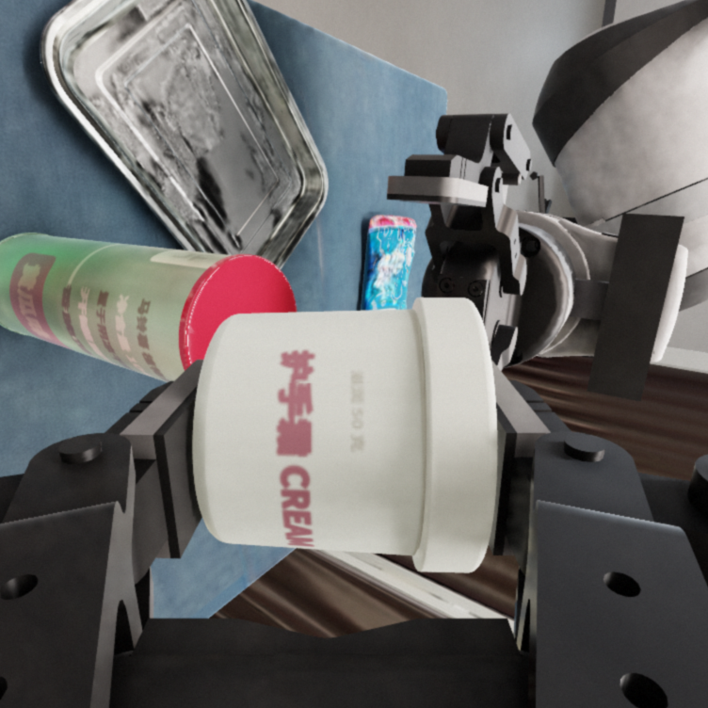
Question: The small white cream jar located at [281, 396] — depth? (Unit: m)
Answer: 0.081

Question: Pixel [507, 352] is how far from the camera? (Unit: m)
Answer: 0.219

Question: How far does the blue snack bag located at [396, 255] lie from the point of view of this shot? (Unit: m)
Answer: 0.648

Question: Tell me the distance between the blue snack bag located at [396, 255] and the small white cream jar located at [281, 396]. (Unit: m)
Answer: 0.588

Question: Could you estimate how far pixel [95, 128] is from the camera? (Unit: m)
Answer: 0.328

